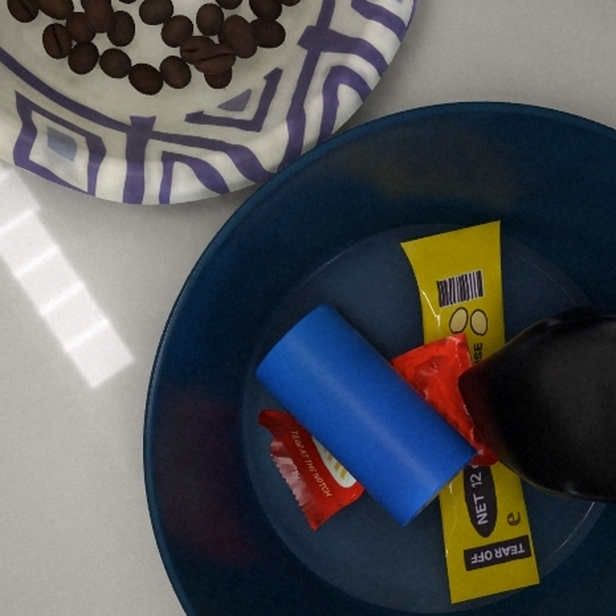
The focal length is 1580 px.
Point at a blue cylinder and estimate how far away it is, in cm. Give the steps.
Position in the image: (350, 400)
Edges: (285, 334), (442, 491)
Size in pixels = √((442 - 285)² + (491 - 334)²) = 222 px
Physical size ≈ 6.0 cm
Distance from the camera = focal length · physical size / size in pixels = 1580 · 6.0 / 222 = 42.7 cm
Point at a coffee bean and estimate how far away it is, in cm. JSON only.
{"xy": [265, 33], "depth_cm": 45.6}
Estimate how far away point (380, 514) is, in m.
0.470
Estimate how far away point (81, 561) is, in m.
0.469
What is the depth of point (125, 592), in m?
0.470
